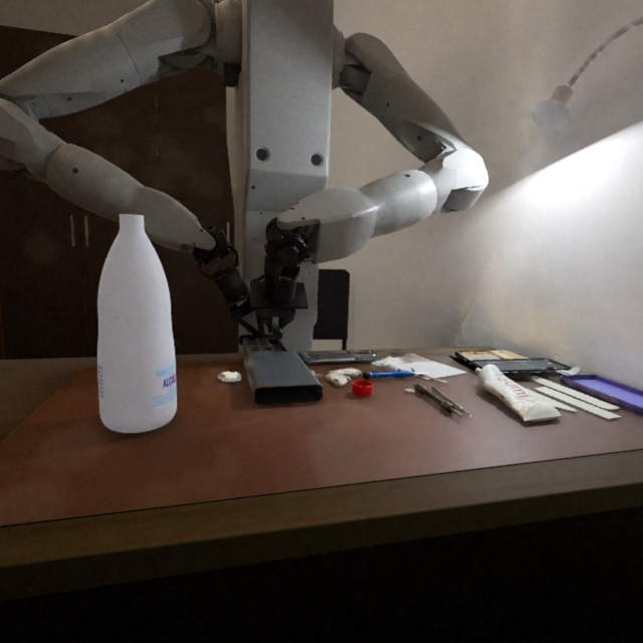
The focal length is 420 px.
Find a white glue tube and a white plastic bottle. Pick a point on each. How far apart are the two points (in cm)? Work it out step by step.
White glue tube: at (524, 400), depth ≈ 57.4 cm
White plastic bottle: at (132, 336), depth ≈ 45.4 cm
Offset across the image ≈ 48.8 cm
Depth offset = 57.4 − 45.4 = 12.0 cm
Total distance = √(offset across the image² + depth offset²) = √(48.8² + 12.0²) = 50.3 cm
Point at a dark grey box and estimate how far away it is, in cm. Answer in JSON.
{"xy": [274, 377], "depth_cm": 61.5}
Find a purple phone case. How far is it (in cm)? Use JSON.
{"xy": [619, 392], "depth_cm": 67.5}
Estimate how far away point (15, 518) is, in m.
0.325
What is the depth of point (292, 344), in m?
1.042
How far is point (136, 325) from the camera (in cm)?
45.4
